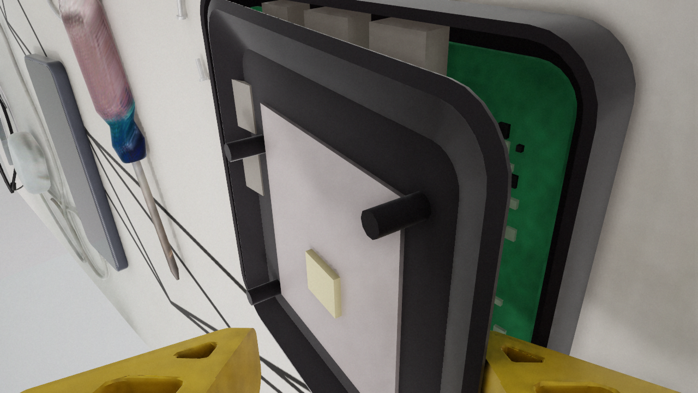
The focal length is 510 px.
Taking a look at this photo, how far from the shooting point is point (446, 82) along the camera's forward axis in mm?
66

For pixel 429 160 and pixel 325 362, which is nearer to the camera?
pixel 429 160

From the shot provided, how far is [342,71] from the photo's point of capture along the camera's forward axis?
3.50 inches

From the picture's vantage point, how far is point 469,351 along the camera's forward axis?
0.255ft

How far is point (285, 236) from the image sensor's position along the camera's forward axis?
14.6 centimetres

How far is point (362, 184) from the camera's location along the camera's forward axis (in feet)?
0.325

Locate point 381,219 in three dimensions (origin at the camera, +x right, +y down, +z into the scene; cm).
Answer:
(0.5, 0.4, 8.0)

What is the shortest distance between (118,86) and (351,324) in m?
0.187

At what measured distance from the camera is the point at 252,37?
121 millimetres

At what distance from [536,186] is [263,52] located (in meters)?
0.071

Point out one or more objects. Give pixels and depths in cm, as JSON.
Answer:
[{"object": "black case cover", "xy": [366, 284], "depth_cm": 11.0}, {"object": "pink handled screwdriver", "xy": [94, 48], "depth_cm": 23.9}, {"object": "phone", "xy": [109, 241], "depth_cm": 37.9}, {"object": "charging cable", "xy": [75, 236], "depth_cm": 51.1}]

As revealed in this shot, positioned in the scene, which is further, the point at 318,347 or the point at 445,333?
the point at 318,347

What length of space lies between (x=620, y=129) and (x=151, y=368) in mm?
80

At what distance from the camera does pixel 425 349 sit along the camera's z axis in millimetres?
99

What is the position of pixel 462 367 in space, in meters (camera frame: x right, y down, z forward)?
(0.018, 0.027, 0.081)

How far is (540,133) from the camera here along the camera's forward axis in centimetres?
8.6

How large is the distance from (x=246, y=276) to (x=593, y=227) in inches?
4.92
